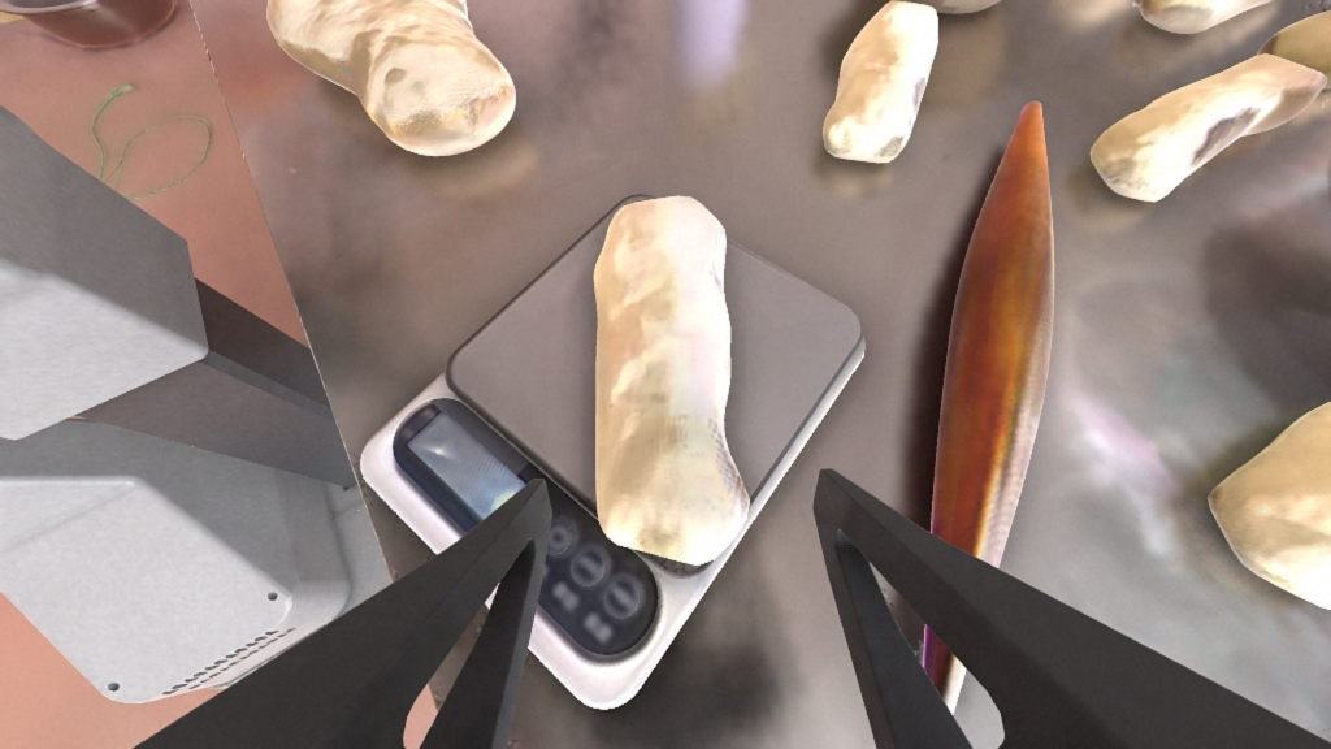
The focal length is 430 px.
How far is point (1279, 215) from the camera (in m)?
0.238
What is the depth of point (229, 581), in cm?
53.9
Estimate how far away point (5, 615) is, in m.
0.869
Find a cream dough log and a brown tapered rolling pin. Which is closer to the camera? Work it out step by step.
Cream dough log: at (663, 247), depth ≈ 15.8 cm
Brown tapered rolling pin: at (1005, 236), depth ≈ 19.4 cm
Depths: 15.8 < 19.4
Answer: cream dough log
